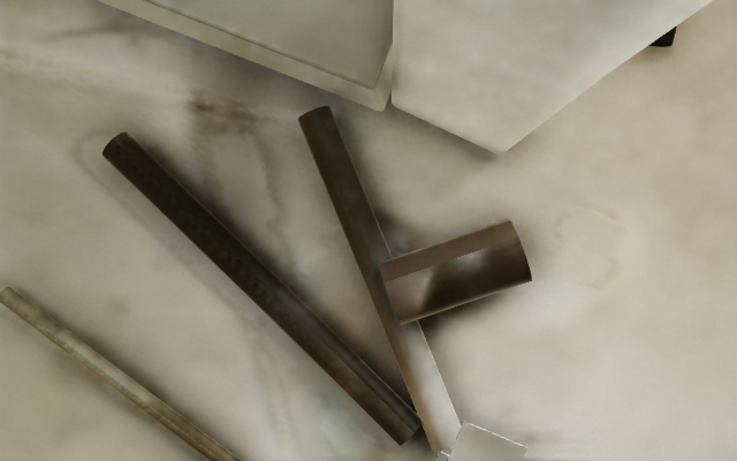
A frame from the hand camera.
**Question:** Work out which of point <509, 2> and point <428, 256> is closer to the camera.
A. point <509, 2>
B. point <428, 256>
**Answer:** A.

**Question:** Work out which of point <466, 106> and the dark rod at <233, 250> is closer to the camera.
A. point <466, 106>
B. the dark rod at <233, 250>
**Answer:** A.

**Question:** Which of point <630, 4> and point <514, 243> is at the greater distance from the camera?
A. point <514, 243>
B. point <630, 4>
**Answer:** A.

**Question:** how far apart the dark rod at <233, 250> and point <483, 438>
A. 46.5 cm
B. 22.8 cm
C. 5.5 cm
D. 11.2 cm
**Answer:** C.

**Question:** Is point <386, 334> less than 20 cm away from where the picture was taken?
A. No
B. Yes
**Answer:** B.

**Question:** Depth reading at point <483, 438>?
A. 6.8 cm
B. 14.4 cm
C. 30.6 cm
**Answer:** B.

**Question:** In three-dimensional space, how far apart are point <466, 106> and point <630, 4>?
A. 6.6 cm
B. 3.5 cm
C. 12.4 cm
D. 23.3 cm
**Answer:** A.

